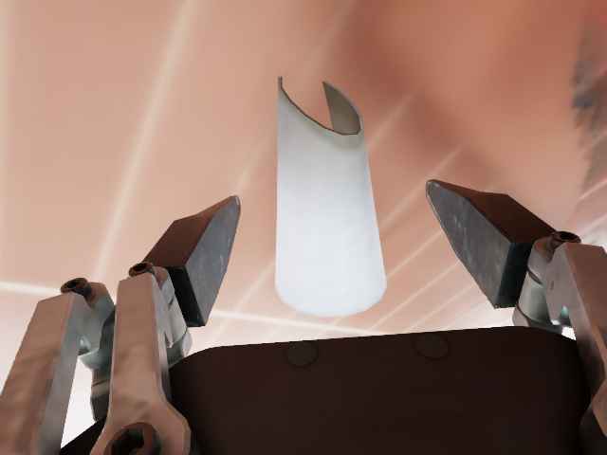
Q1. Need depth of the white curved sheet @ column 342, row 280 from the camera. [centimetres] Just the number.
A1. 13.7

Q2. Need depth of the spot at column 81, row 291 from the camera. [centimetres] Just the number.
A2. 6.8

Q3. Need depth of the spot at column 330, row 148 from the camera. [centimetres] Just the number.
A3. 8.8

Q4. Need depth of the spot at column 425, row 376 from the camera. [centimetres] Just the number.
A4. 4.5

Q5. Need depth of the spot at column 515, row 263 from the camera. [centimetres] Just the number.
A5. 7.8

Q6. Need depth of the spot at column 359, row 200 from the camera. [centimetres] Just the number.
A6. 10.5

